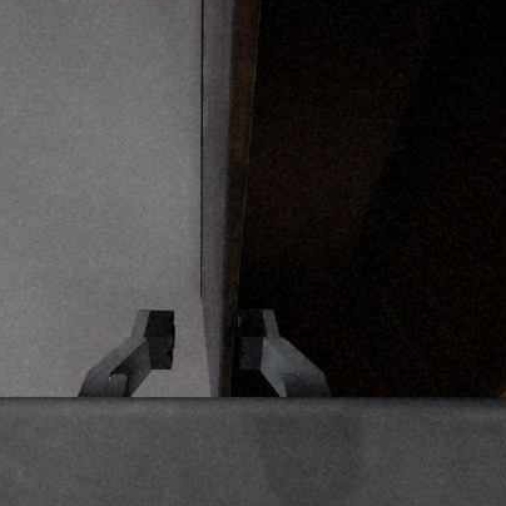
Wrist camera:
horizontal and vertical TCP correction for point <398, 5> - right 10.5 centimetres, up 12.4 centimetres
end effector lateral offset to point <457, 272> - right 13.1 centimetres
axial distance tip to point <457, 272> - 3.5 centimetres
